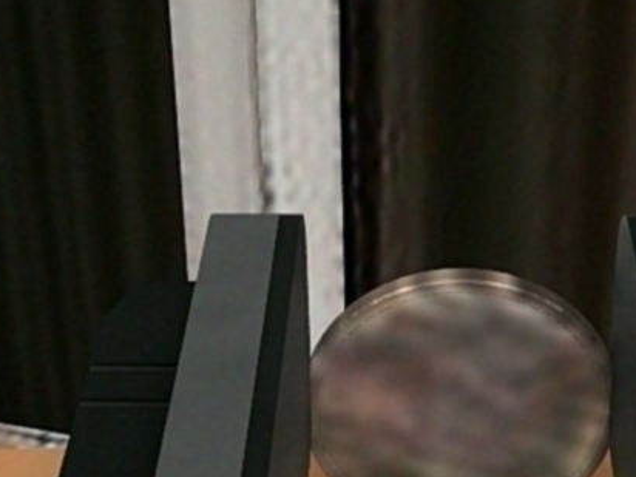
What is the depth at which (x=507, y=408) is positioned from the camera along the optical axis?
5.73 inches

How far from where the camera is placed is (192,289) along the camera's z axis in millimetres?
134

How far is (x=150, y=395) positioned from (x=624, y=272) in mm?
36

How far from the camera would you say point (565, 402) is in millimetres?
145

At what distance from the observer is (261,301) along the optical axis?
0.125 meters

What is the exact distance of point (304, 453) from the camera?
140 millimetres

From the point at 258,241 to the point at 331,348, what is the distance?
0.015 m

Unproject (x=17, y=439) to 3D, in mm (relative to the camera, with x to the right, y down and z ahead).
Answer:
(-87, 58, 543)

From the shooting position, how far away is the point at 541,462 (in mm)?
148

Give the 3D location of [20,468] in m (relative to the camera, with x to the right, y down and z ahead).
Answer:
(-0.027, 0.021, 0.171)

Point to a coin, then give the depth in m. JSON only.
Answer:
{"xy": [428, 369], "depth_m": 0.144}

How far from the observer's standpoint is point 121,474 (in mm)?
116

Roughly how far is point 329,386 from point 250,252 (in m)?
0.019

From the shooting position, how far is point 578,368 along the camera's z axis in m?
0.143

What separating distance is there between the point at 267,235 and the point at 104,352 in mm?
14
